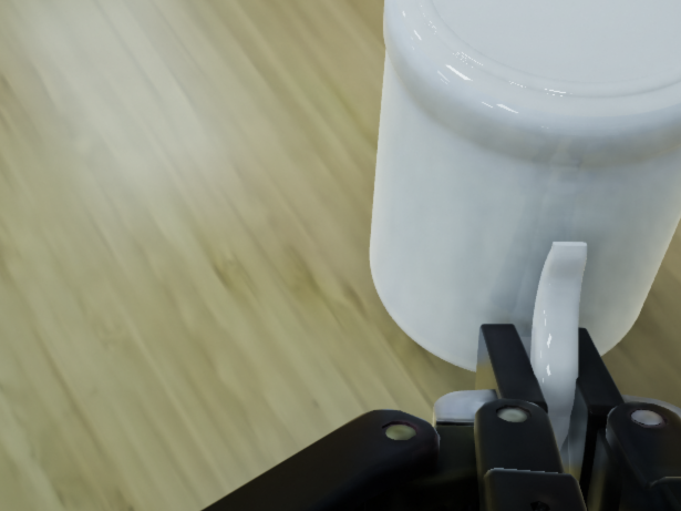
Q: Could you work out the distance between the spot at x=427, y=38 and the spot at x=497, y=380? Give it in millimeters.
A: 61 millimeters
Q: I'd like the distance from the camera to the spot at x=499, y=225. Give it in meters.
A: 0.148 meters
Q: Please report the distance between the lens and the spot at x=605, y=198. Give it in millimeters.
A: 139 millimeters
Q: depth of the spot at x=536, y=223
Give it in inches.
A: 5.7 inches
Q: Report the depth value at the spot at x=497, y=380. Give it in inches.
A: 5.6 inches
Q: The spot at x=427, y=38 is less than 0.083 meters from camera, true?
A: Nope
